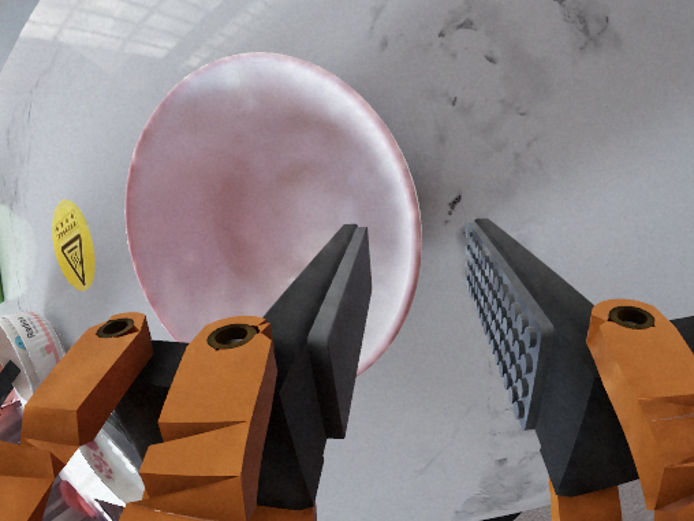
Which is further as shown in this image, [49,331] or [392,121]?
[49,331]

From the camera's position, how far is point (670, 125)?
14.4 cm

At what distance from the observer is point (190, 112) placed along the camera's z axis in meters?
0.165

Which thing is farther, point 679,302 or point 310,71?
point 679,302

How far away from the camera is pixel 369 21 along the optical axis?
7.28 inches

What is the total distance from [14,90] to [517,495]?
0.713 meters

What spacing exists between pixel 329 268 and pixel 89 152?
1.102 ft

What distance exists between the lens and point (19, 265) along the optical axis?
0.402 metres

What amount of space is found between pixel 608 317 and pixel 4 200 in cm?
64.3

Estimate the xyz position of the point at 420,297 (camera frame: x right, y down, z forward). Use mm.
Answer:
(43, 22, 220)

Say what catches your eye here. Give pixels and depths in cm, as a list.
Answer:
- white bowl (28, 387): 36.8 cm

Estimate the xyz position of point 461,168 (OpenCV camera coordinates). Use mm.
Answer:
(61, -50, 192)

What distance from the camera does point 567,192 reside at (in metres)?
0.176

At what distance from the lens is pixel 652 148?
0.498 feet

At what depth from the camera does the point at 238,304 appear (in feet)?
0.706

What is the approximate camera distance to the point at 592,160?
167 mm

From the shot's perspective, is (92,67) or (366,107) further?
(92,67)

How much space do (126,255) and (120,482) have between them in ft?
1.190
